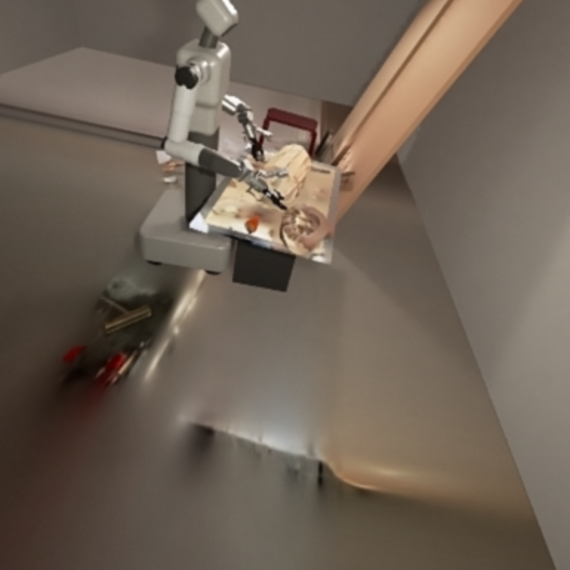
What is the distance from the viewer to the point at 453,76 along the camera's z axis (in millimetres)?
1587

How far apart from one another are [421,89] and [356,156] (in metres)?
0.70

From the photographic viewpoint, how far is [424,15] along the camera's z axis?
218.1 cm

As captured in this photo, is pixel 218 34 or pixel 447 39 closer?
pixel 218 34

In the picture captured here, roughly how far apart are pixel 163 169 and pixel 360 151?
160.8 cm

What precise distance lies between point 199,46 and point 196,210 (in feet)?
2.79

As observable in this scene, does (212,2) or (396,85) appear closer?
(212,2)

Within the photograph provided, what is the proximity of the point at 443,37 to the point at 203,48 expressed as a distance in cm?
156.5

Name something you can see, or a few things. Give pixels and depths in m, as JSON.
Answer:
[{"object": "brown bowl", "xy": [322, 228], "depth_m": 1.560}]

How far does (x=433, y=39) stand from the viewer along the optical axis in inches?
77.63

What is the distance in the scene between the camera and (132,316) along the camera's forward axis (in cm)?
176.2

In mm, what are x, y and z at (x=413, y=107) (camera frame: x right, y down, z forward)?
(783, -1072, 1858)

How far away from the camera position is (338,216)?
2353mm

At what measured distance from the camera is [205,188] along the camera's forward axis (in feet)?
5.80

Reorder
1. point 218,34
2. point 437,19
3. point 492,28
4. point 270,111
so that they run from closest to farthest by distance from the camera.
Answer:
point 218,34 → point 492,28 → point 437,19 → point 270,111

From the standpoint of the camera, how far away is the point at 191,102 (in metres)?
1.24

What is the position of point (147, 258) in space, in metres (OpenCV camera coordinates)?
(-0.793, -0.163, 1.960)

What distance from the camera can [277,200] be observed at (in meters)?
1.42
